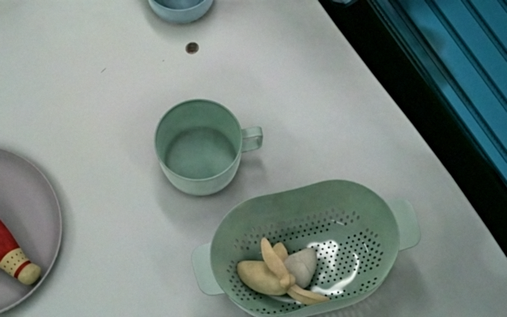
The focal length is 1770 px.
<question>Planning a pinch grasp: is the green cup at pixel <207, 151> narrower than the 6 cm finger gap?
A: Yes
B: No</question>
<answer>B: No</answer>
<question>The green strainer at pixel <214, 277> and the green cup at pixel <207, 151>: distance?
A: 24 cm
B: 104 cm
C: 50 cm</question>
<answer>A: 24 cm</answer>
